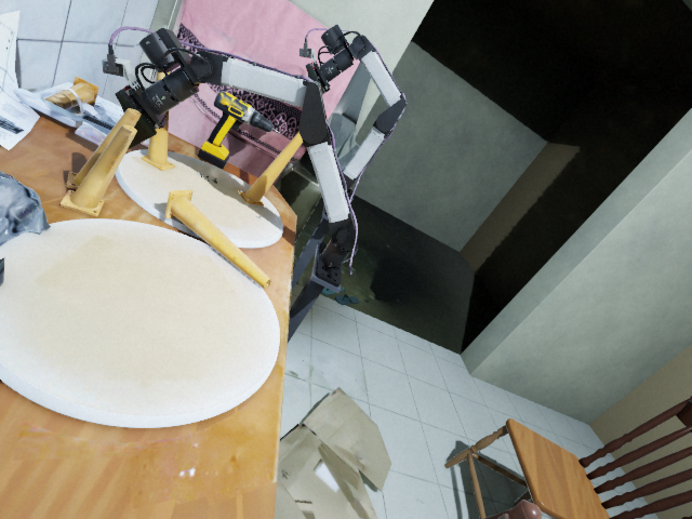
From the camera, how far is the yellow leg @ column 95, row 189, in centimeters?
67 cm
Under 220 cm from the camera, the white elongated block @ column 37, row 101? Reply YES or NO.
YES
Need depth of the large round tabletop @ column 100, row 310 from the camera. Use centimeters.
51 cm
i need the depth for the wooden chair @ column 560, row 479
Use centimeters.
141 cm
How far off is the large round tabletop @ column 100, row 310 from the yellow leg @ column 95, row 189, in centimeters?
28 cm
